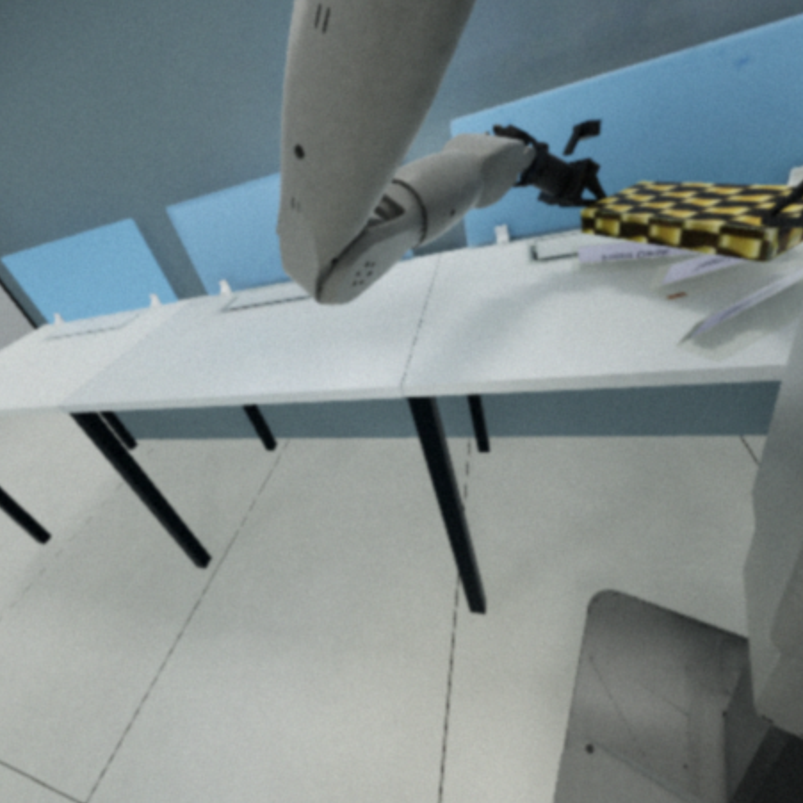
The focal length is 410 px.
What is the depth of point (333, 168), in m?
0.308
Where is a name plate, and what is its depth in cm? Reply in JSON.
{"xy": [786, 303], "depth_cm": 57.6}
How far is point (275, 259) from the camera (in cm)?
129.0
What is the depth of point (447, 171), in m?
0.526
